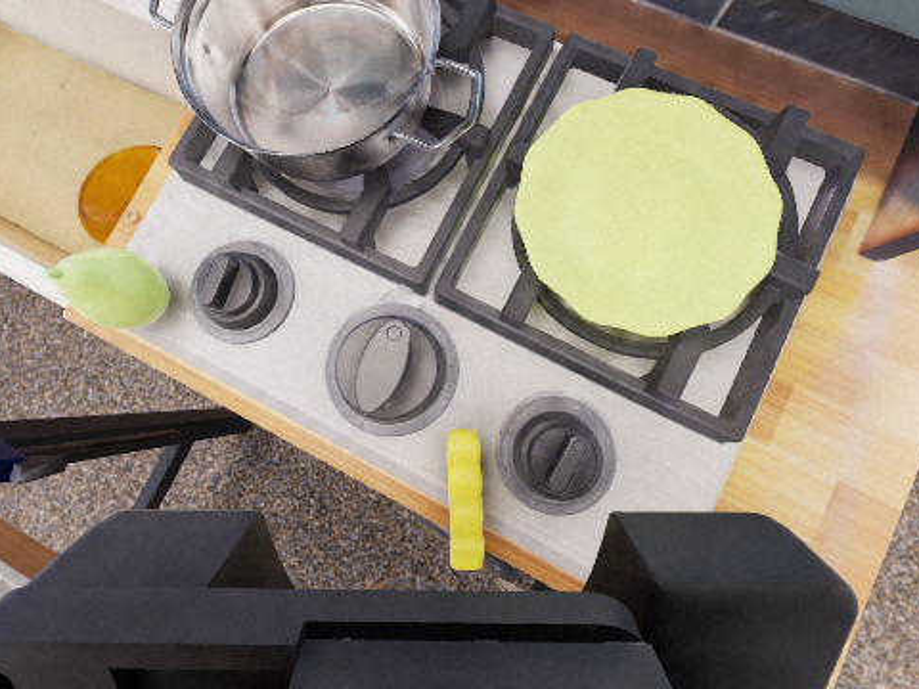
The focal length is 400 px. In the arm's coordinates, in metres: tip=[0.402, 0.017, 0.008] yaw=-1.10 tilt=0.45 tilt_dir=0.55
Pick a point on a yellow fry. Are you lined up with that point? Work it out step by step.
Yellow fry: pixel (462, 441)
Where the gripper would land: (452, 513)
Error right in the picture ≈ 0.006 m
Error up in the picture ≈ 0.050 m
Picture right, in the arm's axes = (cos(yaw), sin(yaw)) = (cos(-1.10), sin(-1.10)) = (0.454, -0.891)
Picture up, in the arm's axes = (-sin(yaw), cos(yaw)) = (0.891, 0.454)
Move = error right × picture right + error up × picture up = 0.006 × (0.454, -0.891) + 0.050 × (0.891, 0.454) = (0.047, 0.017) m
New position = tip + move = (0.402, 0.017) + (0.047, 0.017) = (0.449, 0.034) m
Distance to move = √(0.047² + 0.017²) = 0.050 m
Lined up (within 0.02 m)? 0.050 ≥ 0.02, so no
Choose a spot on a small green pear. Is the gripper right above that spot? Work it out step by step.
Small green pear: pixel (131, 297)
Where the gripper would land: (452, 513)
Error right in the picture ≈ -0.125 m
Error up in the picture ≈ 0.106 m
Picture right, in the arm's axes = (cos(yaw), sin(yaw)) = (cos(-1.10), sin(-1.10)) = (0.454, -0.891)
Picture up, in the arm's axes = (-sin(yaw), cos(yaw)) = (0.891, 0.454)
Move = error right × picture right + error up × picture up = -0.125 × (0.454, -0.891) + 0.106 × (0.891, 0.454) = (0.038, 0.159) m
New position = tip + move = (0.402, 0.017) + (0.038, 0.159) = (0.440, 0.176) m
Distance to move = √(0.038² + 0.159²) = 0.163 m
Lined up (within 0.02 m)? 0.163 ≥ 0.02, so no
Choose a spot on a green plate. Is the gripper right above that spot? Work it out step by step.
Green plate: pixel (659, 211)
Where the gripper would land: (452, 513)
Error right in the picture ≈ 0.083 m
Error up in the picture ≈ 0.138 m
Picture right, in the arm's axes = (cos(yaw), sin(yaw)) = (cos(-1.10), sin(-1.10)) = (0.454, -0.891)
Picture up, in the arm's axes = (-sin(yaw), cos(yaw)) = (0.891, 0.454)
Move = error right × picture right + error up × picture up = 0.083 × (0.454, -0.891) + 0.138 × (0.891, 0.454) = (0.161, -0.011) m
New position = tip + move = (0.402, 0.017) + (0.161, -0.011) = (0.563, 0.006) m
Distance to move = √(0.161² + (-0.011)²) = 0.161 m
Lined up (within 0.02 m)? 0.161 ≥ 0.02, so no
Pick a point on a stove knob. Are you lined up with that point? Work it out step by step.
Stove knob: pixel (374, 355)
Where the gripper would land: (452, 513)
Error right in the picture ≈ -0.028 m
Error up in the picture ≈ 0.082 m
Picture right, in the arm's axes = (cos(yaw), sin(yaw)) = (cos(-1.10), sin(-1.10)) = (0.454, -0.891)
Picture up, in the arm's axes = (-sin(yaw), cos(yaw)) = (0.891, 0.454)
Move = error right × picture right + error up × picture up = -0.028 × (0.454, -0.891) + 0.082 × (0.891, 0.454) = (0.060, 0.062) m
New position = tip + move = (0.402, 0.017) + (0.060, 0.062) = (0.462, 0.079) m
Distance to move = √(0.060² + 0.062²) = 0.086 m
Lined up (within 0.02 m)? 0.086 ≥ 0.02, so no
